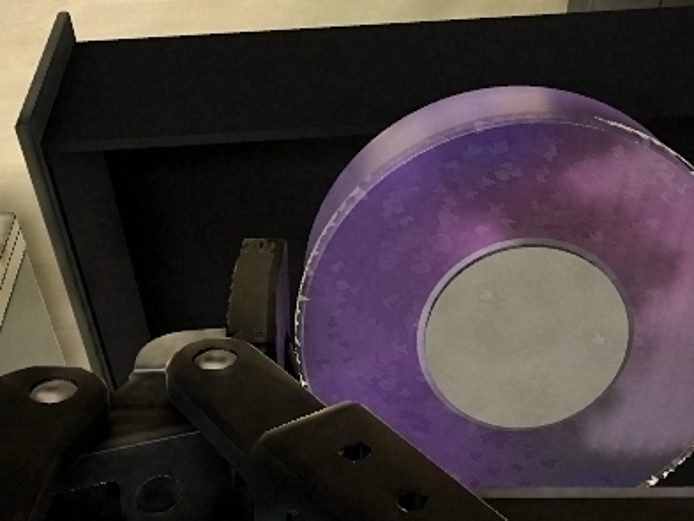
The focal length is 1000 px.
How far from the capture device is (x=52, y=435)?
106 mm

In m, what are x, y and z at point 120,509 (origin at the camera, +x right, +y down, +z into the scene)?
(-0.026, 0.029, 0.117)

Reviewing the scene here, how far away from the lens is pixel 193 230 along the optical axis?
10.73 inches

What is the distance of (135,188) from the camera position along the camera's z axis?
0.26 m

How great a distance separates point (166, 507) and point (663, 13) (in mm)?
172

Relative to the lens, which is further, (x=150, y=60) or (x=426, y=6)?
(x=426, y=6)

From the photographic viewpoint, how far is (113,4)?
22.75 inches

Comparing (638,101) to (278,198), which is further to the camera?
(278,198)

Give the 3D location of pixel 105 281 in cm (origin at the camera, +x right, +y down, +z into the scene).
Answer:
(-6.0, 0.5, 24.9)

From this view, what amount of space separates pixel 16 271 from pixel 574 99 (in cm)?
55.1

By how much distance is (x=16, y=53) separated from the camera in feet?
1.96

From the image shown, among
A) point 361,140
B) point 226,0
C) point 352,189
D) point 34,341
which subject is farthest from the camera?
point 34,341

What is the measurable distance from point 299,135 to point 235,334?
8.4 centimetres

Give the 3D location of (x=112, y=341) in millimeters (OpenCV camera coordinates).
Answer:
(-59, 20, 252)

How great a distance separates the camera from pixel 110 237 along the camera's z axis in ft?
0.84

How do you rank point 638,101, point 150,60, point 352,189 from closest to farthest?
point 352,189 < point 638,101 < point 150,60

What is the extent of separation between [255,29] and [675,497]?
52.5 centimetres

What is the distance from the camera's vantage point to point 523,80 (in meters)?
0.21

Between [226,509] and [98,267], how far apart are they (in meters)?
0.13

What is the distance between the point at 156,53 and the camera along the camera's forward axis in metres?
0.23

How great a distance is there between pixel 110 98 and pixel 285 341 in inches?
3.46

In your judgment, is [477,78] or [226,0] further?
[226,0]

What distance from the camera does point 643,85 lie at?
8.29 inches
